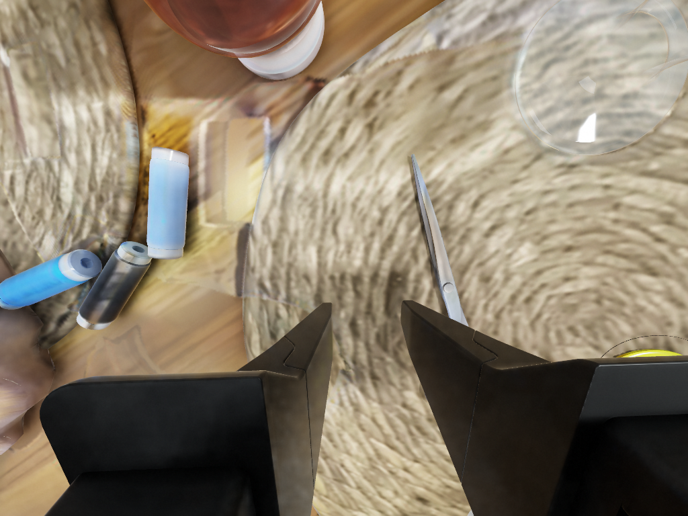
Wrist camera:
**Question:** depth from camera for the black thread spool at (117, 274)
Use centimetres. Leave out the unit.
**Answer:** 13.6

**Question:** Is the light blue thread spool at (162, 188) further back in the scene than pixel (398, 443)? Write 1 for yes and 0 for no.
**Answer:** 0

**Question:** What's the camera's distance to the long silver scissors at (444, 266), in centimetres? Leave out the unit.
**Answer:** 13.0

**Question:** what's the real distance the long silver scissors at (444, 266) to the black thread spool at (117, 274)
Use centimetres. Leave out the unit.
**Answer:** 16.9

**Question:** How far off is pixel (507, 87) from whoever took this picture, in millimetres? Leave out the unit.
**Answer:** 121

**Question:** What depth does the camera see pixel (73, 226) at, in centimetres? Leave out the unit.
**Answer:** 14.6

